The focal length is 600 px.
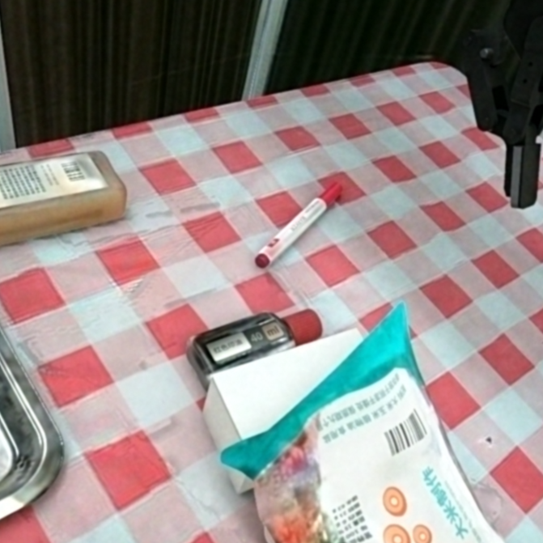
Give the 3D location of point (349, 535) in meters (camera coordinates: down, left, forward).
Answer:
(0.152, -0.045, 0.339)

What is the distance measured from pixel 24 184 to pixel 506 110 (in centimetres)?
36.2

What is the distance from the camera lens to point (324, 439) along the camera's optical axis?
0.340 m

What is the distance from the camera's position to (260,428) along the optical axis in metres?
0.372

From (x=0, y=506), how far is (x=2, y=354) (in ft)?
0.339

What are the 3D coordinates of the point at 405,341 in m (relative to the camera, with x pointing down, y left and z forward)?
(0.049, -0.093, 0.410)

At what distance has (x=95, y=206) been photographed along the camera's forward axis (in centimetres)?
50.6

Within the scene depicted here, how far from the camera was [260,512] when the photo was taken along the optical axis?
1.063ft

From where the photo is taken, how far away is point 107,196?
1.658 ft

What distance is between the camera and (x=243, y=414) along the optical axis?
37.6 centimetres

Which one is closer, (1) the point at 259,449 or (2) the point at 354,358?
(1) the point at 259,449

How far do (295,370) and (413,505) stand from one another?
0.375 feet

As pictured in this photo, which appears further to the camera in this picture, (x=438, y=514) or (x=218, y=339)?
(x=218, y=339)

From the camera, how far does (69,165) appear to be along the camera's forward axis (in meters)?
0.514

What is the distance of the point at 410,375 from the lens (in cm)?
39.9

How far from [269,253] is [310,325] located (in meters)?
0.087

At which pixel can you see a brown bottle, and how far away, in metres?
[72, 182], 0.502 metres

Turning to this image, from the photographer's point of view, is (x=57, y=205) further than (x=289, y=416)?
Yes
